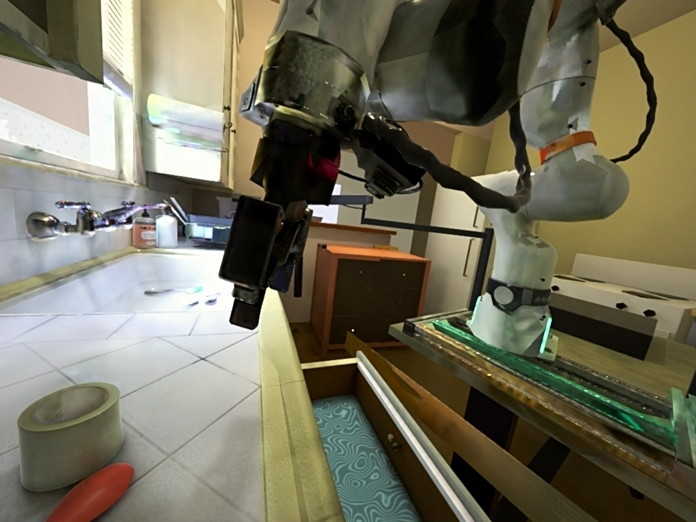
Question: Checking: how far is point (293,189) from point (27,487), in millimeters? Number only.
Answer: 289

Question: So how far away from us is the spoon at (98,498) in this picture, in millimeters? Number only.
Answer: 169

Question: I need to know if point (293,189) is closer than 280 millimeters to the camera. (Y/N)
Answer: Y

